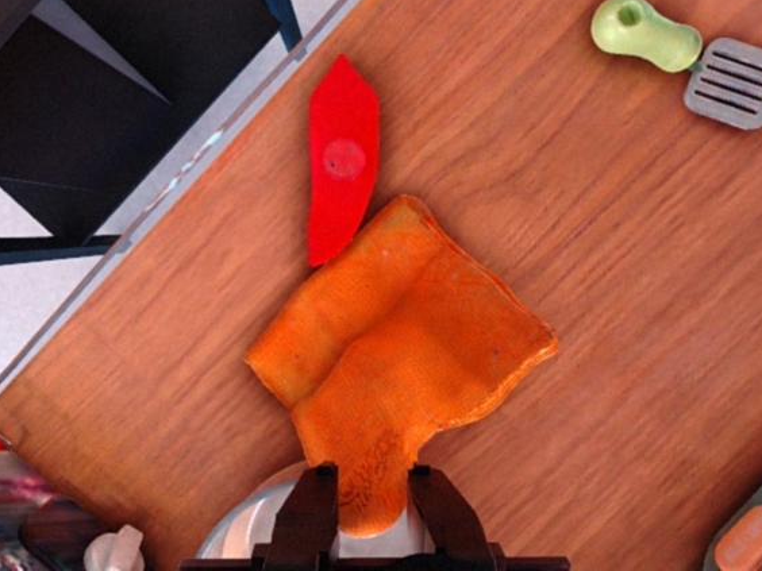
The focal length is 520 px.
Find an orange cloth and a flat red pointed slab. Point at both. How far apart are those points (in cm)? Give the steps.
Orange cloth: pixel (412, 359), depth ≈ 20.9 cm
Flat red pointed slab: pixel (351, 176), depth ≈ 22.4 cm
Gap in the image plane ≈ 8.0 cm
Depth gap = 22.4 - 20.9 = 1.5 cm
Distance = sqrt(gap in the image plane^2 + depth gap^2) = sqrt(8.0^2 + 1.5^2) = 8.1 cm
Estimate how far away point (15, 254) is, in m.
0.637
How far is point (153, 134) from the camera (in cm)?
76.5
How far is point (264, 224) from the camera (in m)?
0.241
